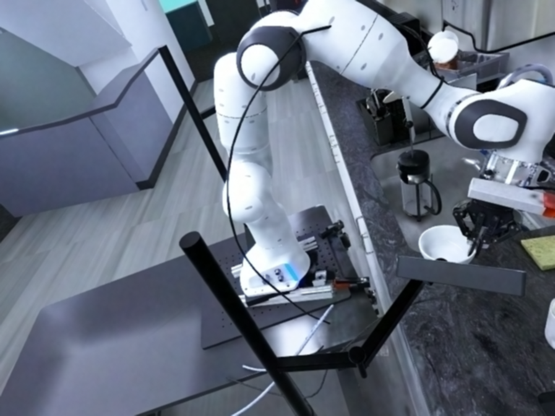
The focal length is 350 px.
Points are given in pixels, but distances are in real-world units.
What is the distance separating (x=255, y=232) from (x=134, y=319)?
1.954 ft

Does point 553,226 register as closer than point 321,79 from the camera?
Yes

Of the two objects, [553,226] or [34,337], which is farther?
[34,337]

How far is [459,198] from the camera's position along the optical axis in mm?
1221

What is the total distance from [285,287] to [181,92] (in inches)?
25.43

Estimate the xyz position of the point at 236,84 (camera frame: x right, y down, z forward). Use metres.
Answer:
(-0.078, -0.238, 0.672)

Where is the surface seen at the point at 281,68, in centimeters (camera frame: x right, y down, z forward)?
(0.7, -23.0, 57.5)

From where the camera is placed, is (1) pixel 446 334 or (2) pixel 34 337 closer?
(1) pixel 446 334

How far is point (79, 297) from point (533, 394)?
1.444 meters

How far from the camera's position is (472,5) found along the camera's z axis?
915 millimetres

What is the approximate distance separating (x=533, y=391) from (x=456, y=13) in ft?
3.165

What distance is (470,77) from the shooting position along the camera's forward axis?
1.149 meters

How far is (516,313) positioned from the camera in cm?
72.5

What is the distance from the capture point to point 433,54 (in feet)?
4.408

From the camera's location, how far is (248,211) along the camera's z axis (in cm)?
77.4

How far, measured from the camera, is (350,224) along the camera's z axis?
223.1 cm

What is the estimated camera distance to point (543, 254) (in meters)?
0.790
